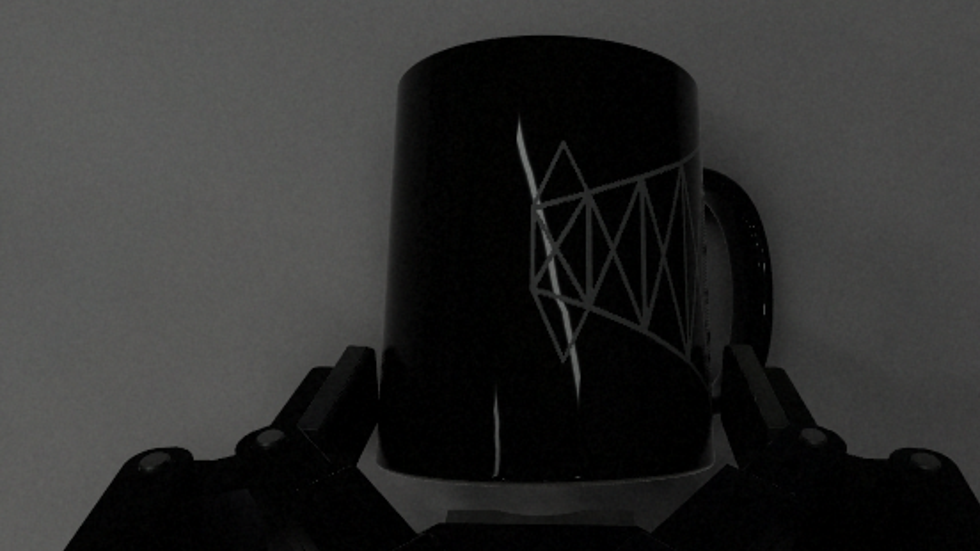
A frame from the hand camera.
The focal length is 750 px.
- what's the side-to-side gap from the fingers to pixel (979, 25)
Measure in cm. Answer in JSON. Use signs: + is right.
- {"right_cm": 16.1}
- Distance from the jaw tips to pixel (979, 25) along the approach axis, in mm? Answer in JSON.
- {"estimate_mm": 115}
